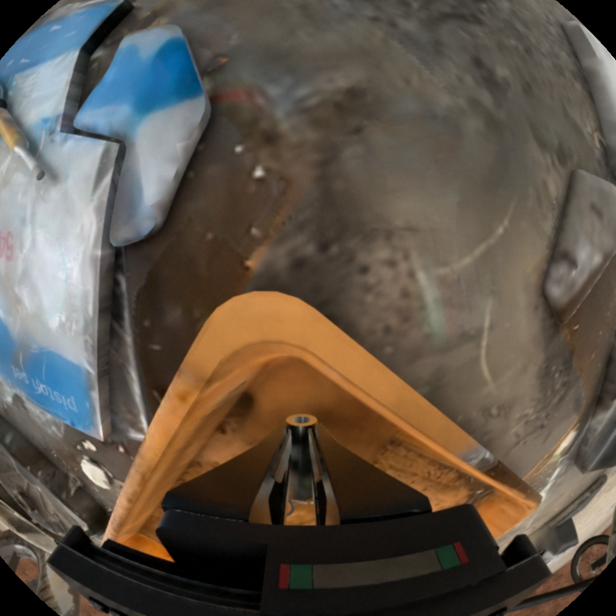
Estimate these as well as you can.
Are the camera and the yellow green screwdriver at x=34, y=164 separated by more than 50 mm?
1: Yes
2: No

1

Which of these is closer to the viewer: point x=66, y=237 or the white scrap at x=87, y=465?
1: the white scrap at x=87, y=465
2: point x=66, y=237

2

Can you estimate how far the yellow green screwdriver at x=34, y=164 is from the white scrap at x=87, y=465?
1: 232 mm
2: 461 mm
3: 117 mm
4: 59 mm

1

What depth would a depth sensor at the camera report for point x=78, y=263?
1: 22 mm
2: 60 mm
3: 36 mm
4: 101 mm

4

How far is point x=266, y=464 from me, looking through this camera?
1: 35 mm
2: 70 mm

2

